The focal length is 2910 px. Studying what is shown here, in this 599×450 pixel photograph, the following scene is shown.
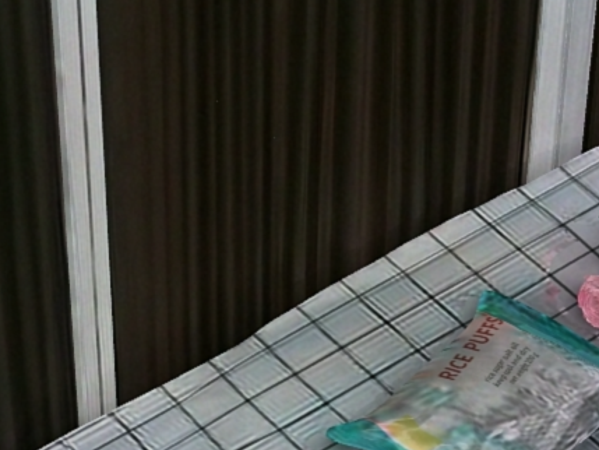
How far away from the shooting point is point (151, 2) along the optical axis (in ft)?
7.15

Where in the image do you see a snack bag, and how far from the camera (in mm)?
(490, 401), 2277 mm

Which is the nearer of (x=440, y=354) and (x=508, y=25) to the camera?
(x=440, y=354)

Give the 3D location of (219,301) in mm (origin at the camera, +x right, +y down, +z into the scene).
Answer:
(-67, 64, 2457)

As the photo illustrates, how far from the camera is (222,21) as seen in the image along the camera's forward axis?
7.389 ft

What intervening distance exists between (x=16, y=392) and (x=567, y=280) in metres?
0.47

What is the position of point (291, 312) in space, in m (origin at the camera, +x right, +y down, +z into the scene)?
(-0.007, 0.072, 2.402)

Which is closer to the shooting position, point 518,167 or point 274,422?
point 274,422

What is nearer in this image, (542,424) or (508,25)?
(542,424)

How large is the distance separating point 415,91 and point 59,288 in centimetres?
39.8

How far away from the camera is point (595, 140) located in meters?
2.80

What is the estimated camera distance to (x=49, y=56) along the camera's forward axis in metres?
2.11

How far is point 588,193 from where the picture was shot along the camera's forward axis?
2507 mm

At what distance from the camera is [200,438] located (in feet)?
7.55

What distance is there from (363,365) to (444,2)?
0.32 m

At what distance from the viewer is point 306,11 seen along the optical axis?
232.0 cm

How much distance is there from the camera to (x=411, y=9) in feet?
7.95

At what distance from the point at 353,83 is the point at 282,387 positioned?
0.27 metres
